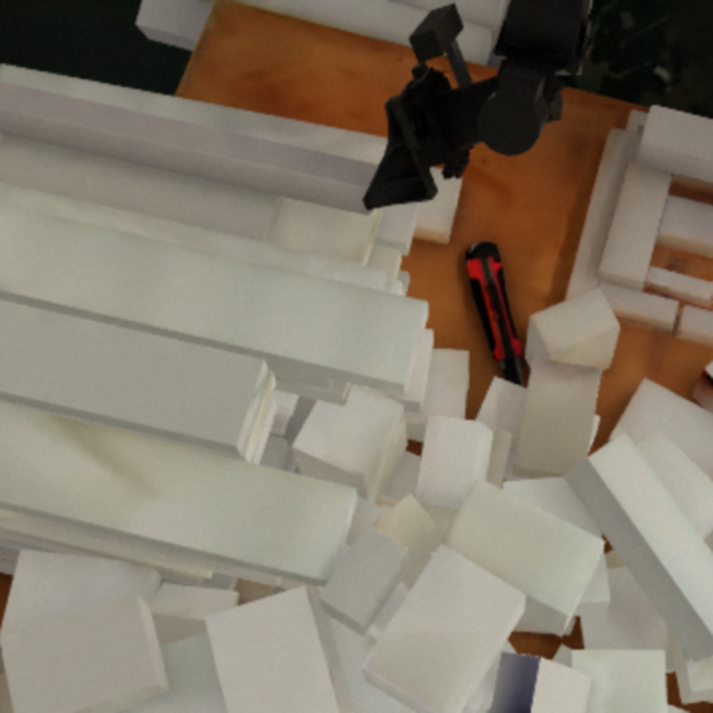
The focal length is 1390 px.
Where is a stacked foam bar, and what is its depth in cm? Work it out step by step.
Pixel: (86, 468)
Edges: (89, 530), (114, 429)
Apparent size = sqrt((114 - 89)^2 + (530 - 429)^2) = 104 px
Physical size ≈ 8.4 cm
Depth = focal length * physical size / apparent size = 1390 * 8.4 / 104 = 112.3 cm
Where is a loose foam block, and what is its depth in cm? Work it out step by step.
Pixel: (127, 664)
Edges: (10, 690), (158, 642)
Apparent size = sqrt((158 - 10)^2 + (690 - 642)^2) = 156 px
Physical size ≈ 11.4 cm
Depth = focal length * physical size / apparent size = 1390 * 11.4 / 156 = 101.6 cm
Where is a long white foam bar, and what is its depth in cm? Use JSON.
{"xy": [105, 137], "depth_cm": 137.4}
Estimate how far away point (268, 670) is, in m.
1.066
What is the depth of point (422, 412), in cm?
140.3
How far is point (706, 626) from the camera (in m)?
1.163
